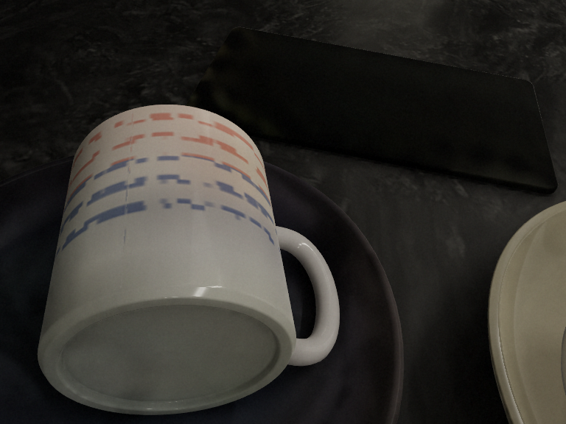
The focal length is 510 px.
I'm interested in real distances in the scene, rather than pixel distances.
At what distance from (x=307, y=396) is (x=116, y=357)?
81mm

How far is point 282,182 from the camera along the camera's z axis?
26.9 cm

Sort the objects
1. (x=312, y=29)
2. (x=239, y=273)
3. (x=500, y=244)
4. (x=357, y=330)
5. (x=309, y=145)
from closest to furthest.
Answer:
1. (x=239, y=273)
2. (x=357, y=330)
3. (x=500, y=244)
4. (x=309, y=145)
5. (x=312, y=29)

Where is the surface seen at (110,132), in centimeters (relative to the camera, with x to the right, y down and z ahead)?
(-6.4, -3.0, 19.0)

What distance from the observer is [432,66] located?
1.332 feet

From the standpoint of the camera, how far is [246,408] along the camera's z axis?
20.0cm

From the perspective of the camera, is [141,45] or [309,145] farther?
[141,45]

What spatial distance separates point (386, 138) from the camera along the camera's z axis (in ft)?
1.098

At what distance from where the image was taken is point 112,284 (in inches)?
5.57

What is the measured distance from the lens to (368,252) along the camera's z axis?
23.7 cm

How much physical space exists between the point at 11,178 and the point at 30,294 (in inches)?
2.31

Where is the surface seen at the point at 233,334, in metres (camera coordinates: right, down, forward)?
(-0.016, 0.039, 0.164)

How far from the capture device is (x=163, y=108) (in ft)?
0.637

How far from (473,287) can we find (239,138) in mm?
147

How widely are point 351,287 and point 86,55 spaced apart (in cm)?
27.0

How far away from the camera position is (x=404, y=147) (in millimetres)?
329

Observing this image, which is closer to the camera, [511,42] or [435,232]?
[435,232]
